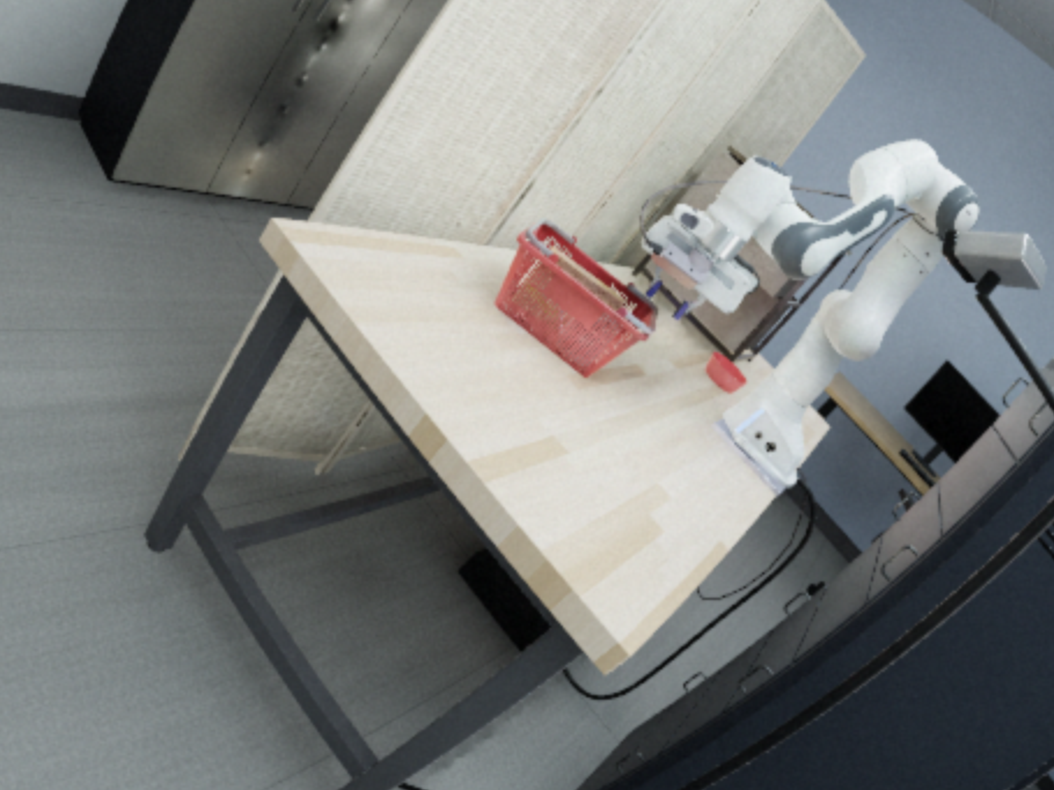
[request] What's the actual width of the red basket seen at (645, 313)? I need it in centimetres. Answer in JSON.
[reply] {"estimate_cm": 25}
[request] How far does the camera sit from the red basket seen at (645, 313)? I need it in centimetres. Answer in JSON.
[reply] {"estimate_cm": 134}
